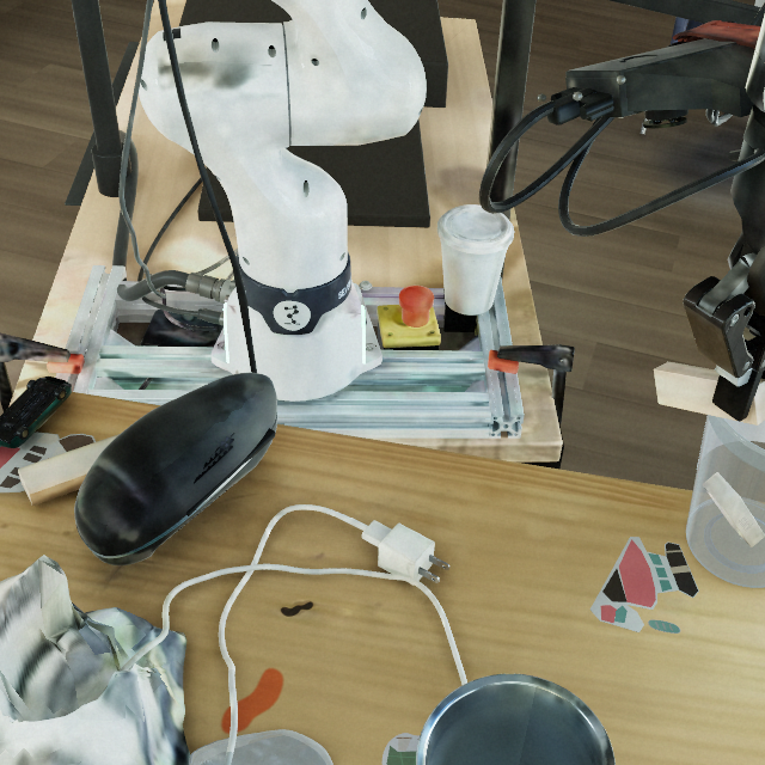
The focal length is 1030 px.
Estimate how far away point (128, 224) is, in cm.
88.4
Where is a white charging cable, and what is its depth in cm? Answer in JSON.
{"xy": [380, 530], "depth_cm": 69.8}
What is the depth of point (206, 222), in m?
1.427
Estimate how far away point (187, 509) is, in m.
0.669
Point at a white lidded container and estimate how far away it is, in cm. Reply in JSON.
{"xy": [475, 251], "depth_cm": 119.9}
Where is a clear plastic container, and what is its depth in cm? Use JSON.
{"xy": [756, 545], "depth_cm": 69.0}
